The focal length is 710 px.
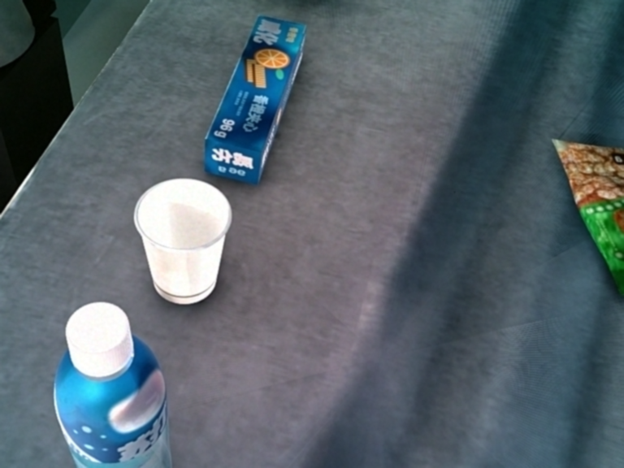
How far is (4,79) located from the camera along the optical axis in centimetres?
73.7

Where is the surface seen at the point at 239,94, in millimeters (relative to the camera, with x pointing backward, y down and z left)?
(-692, -135, 70)

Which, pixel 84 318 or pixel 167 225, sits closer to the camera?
pixel 84 318

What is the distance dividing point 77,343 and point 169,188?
0.785ft

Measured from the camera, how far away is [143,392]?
14.67 inches

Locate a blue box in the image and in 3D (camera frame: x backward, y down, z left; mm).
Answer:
[242,115], at (-674, -112, 66)

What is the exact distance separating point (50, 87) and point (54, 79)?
0.01 meters

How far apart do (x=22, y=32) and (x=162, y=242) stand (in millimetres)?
323

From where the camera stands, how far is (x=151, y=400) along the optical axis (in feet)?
1.25

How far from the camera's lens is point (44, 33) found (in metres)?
0.79

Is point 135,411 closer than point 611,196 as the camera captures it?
Yes

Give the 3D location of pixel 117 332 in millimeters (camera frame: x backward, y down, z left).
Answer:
(-344, 48, 94)

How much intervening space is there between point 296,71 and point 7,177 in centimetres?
35.3

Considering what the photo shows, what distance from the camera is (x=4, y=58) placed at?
29.01 inches

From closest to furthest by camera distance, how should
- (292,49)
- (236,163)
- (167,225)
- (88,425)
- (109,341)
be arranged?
1. (109,341)
2. (88,425)
3. (167,225)
4. (236,163)
5. (292,49)

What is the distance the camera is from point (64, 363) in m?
0.37

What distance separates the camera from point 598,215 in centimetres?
68.8

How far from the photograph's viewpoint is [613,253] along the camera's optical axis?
66.6 cm
